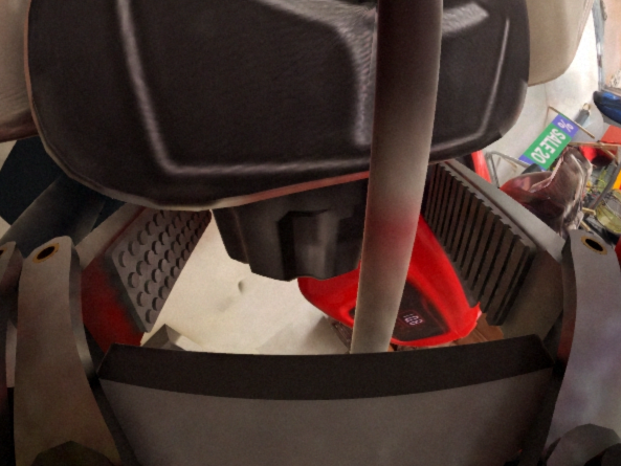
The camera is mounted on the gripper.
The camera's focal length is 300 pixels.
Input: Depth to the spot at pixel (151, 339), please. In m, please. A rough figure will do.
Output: 1.24 metres.
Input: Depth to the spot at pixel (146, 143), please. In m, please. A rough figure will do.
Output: 0.03 metres.
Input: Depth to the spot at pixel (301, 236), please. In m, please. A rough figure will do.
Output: 0.07 metres.
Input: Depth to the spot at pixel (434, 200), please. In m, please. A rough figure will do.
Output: 0.09 metres.
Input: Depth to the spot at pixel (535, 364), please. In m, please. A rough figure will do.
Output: 0.02 metres.
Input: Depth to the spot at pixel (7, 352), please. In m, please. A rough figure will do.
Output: 0.18 metres.
